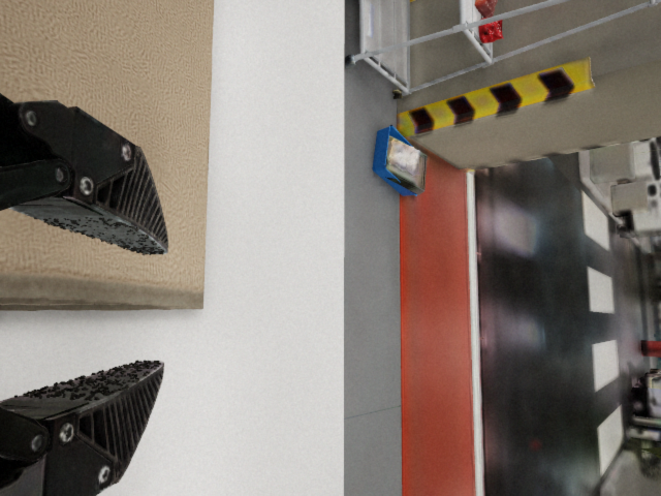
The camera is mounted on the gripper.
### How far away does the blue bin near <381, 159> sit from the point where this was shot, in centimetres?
196.3 centimetres

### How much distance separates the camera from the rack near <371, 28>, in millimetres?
1917 millimetres

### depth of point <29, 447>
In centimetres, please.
10.6 centimetres

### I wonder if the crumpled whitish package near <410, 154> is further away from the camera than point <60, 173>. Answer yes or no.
yes

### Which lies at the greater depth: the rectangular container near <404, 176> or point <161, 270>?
the rectangular container near <404, 176>

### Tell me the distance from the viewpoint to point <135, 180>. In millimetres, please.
157 millimetres

